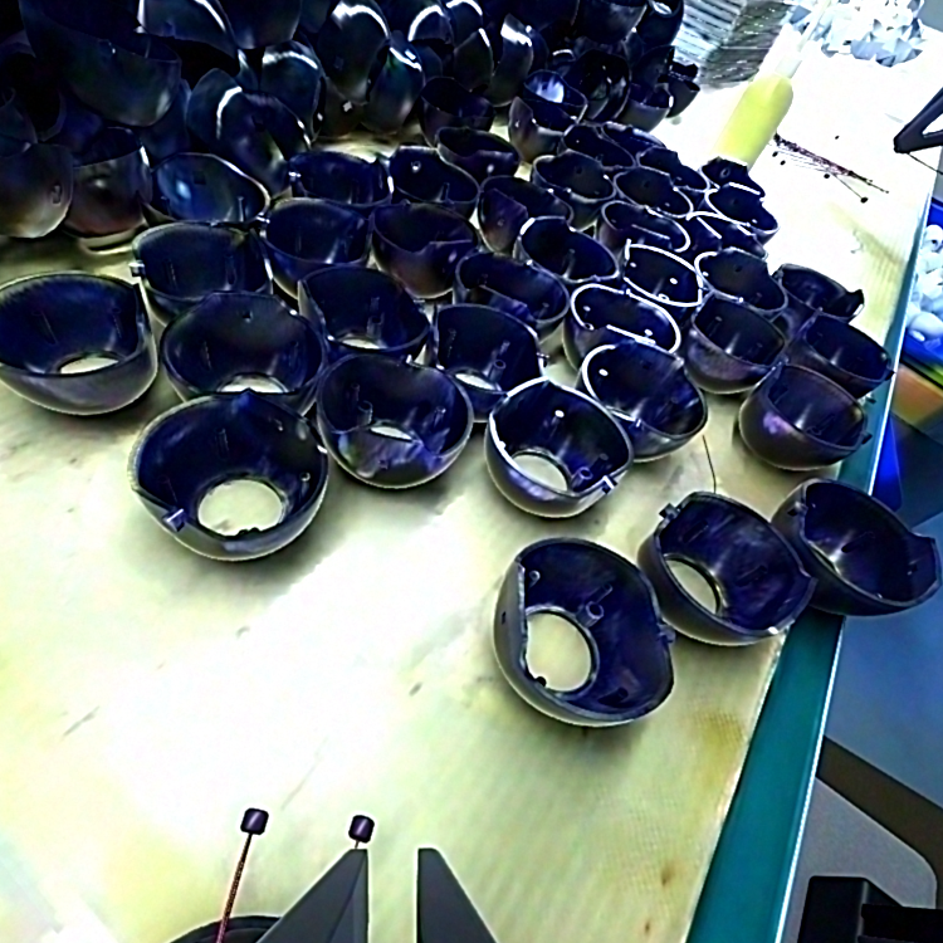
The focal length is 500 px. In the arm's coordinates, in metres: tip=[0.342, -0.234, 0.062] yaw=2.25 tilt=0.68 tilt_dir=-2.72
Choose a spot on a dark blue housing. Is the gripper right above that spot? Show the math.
Dark blue housing: pixel (721, 537)
Going straight down, the gripper lands at: (349, 873)
Error right in the picture ≈ 0.159 m
Error up in the picture ≈ 0.127 m
Picture right, in the arm's axes = (cos(yaw), sin(yaw)) = (cos(2.25), sin(2.25)) = (-0.628, 0.778)
Picture up, in the arm's axes = (-sin(yaw), cos(yaw)) = (-0.778, -0.628)
Move = error right × picture right + error up × picture up = 0.159 × (-0.628, 0.778) + 0.127 × (-0.778, -0.628) = (-0.199, 0.044) m
Goal = tip + move = (0.342, -0.234) + (-0.199, 0.044) = (0.143, -0.190) m
Length of the move = √((-0.199)² + 0.044²) = 0.204 m
Lined up (within 0.02 m)? 0.204 ≥ 0.02, so no
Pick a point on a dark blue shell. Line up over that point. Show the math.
Dark blue shell: pixel (53, 326)
Going straight down, the gripper lands at: (349, 873)
Error right in the picture ≈ -0.147 m
Error up in the picture ≈ 0.202 m
Picture right, in the arm's axes = (cos(yaw), sin(yaw)) = (cos(2.25), sin(2.25)) = (-0.628, 0.778)
Picture up, in the arm's axes = (-sin(yaw), cos(yaw)) = (-0.778, -0.628)
Move = error right × picture right + error up × picture up = -0.147 × (-0.628, 0.778) + 0.202 × (-0.778, -0.628) = (-0.065, -0.241) m
Goal = tip + move = (0.342, -0.234) + (-0.065, -0.241) = (0.277, -0.475) m
Length of the move = √((-0.065)² + (-0.241)²) = 0.250 m
Lined up before the move (within 0.02 m)? 0.250 ≥ 0.02, so no
